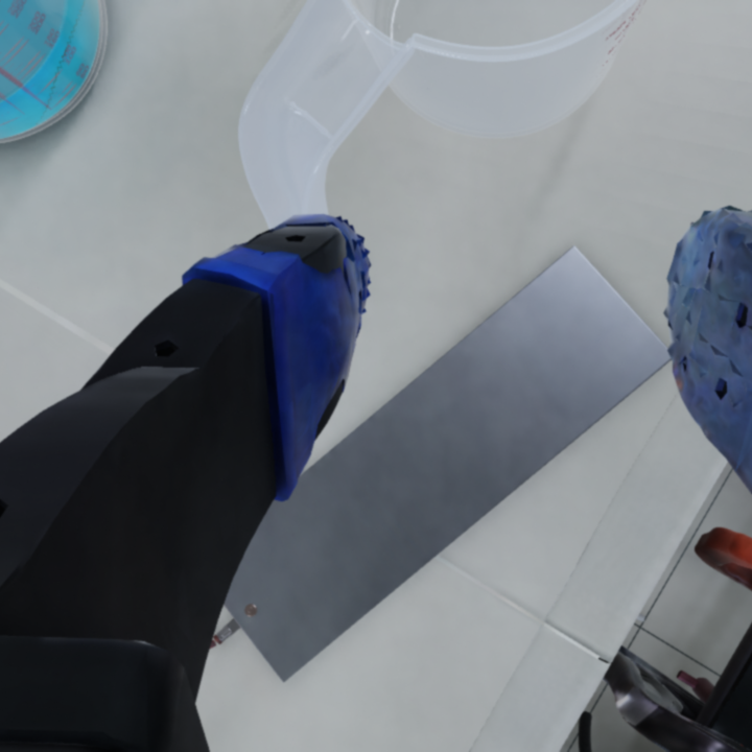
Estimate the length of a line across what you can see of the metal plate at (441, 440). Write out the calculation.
Real span ≈ 4.4 cm
Opposite edges: (370, 416), (466, 530)
Span in the image = √((466 − 370)² + (530 − 416)²) = 149 px
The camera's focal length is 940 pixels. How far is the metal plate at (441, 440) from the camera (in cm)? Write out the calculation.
Distance = focal length × real span / span in the image = 940 × 4.4 / 149 = 27.8 cm
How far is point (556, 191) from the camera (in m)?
0.283
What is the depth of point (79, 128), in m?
0.304
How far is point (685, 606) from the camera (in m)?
1.184
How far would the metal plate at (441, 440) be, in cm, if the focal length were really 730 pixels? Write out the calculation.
Distance = focal length × real span / span in the image = 730 × 4.4 / 149 = 21.6 cm
